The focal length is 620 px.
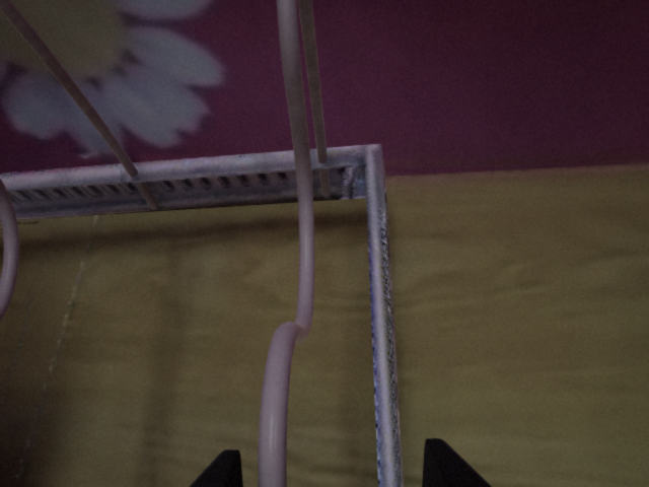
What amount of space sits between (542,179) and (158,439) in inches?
9.91

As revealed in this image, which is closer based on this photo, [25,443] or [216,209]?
[25,443]

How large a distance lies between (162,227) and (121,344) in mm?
78

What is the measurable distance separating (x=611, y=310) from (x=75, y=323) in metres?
0.294

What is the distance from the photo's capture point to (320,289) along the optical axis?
34.4 cm

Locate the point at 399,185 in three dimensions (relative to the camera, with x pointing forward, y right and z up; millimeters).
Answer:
(369, 44, 35)

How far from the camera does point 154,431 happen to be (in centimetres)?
32.0

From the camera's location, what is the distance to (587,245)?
326 millimetres

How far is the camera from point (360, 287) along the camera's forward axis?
33.9cm

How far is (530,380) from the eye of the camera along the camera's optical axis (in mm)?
296

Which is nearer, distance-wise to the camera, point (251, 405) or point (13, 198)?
point (251, 405)

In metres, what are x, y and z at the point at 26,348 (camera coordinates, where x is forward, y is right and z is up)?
(0.361, -0.173, -0.061)

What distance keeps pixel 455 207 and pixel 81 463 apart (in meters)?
0.243

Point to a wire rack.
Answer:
[266, 179]

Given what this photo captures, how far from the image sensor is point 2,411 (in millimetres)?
343

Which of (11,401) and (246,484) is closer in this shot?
(246,484)

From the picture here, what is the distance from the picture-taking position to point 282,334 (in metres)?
0.115

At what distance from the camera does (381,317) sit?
268 mm
